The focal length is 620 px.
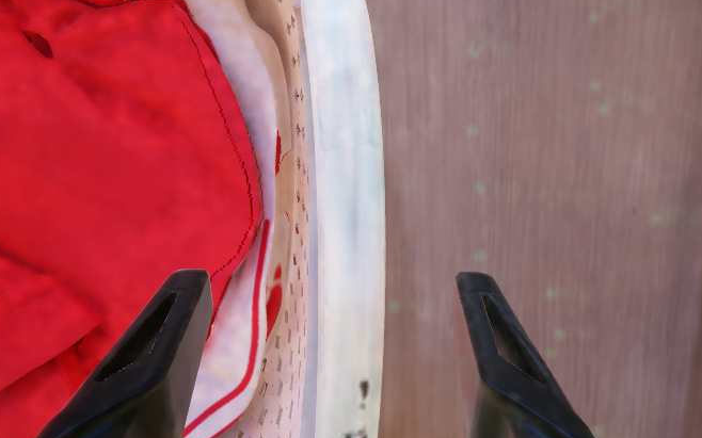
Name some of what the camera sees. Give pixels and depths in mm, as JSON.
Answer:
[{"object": "white clothing", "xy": [232, 339], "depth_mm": 203}]

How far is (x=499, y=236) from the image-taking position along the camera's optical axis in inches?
10.06

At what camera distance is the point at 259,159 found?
198mm

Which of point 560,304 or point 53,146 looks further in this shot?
point 560,304

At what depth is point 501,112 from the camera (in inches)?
9.61

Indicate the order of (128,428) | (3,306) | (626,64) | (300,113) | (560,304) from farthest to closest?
(560,304), (626,64), (300,113), (3,306), (128,428)

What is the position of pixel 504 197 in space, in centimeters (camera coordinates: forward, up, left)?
(25.2, 0.9, -6.2)

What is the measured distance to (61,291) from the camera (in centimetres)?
20.1

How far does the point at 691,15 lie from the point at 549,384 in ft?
0.71

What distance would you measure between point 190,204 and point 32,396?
0.275ft

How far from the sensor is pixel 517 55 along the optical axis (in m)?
0.24

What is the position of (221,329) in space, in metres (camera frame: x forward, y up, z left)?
(0.206, -0.036, 0.042)

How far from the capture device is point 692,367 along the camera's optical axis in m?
0.27

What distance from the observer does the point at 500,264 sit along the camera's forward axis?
0.847 feet

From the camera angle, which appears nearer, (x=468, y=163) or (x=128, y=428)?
(x=128, y=428)

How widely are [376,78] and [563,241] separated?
19.4 centimetres

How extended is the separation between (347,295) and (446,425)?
0.21 meters

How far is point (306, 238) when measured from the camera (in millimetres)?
198
